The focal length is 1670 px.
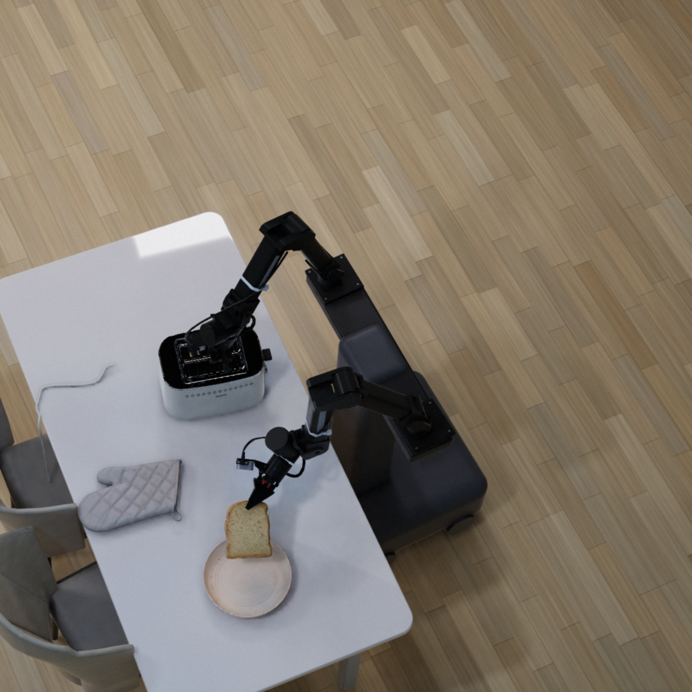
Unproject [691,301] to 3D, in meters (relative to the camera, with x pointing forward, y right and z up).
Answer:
(5.704, 1.179, 0.151)

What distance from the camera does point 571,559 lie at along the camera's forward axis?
17.091 ft

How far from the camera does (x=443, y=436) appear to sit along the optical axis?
432.1 centimetres

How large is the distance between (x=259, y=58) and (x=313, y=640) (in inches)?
102.50

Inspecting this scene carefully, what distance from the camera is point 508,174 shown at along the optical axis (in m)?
5.926

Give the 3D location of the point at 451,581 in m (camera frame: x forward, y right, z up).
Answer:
(5.150, 0.324, -0.728)

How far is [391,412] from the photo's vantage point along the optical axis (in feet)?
13.665

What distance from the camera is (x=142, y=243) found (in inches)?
189.97

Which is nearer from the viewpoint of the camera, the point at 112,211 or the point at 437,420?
the point at 437,420

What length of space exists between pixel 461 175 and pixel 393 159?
0.247 meters

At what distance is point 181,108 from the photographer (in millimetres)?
5990

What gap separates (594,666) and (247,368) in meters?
1.485

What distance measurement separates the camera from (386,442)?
475.0 centimetres

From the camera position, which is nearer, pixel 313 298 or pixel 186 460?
pixel 186 460

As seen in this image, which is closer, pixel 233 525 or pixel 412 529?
pixel 233 525

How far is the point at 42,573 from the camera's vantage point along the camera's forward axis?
4.518 m

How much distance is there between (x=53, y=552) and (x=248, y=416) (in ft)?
2.273
